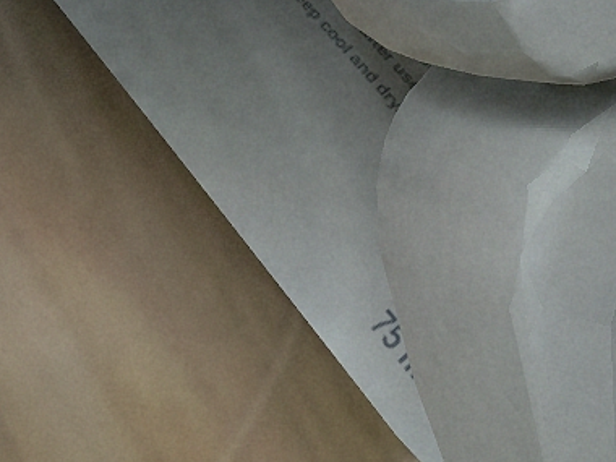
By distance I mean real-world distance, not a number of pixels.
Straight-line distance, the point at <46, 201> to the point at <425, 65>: six centimetres.
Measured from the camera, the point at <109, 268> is thirty-two centimetres away.
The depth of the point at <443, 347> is twenty-three centimetres.
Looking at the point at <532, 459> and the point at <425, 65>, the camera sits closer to the point at <532, 459>.
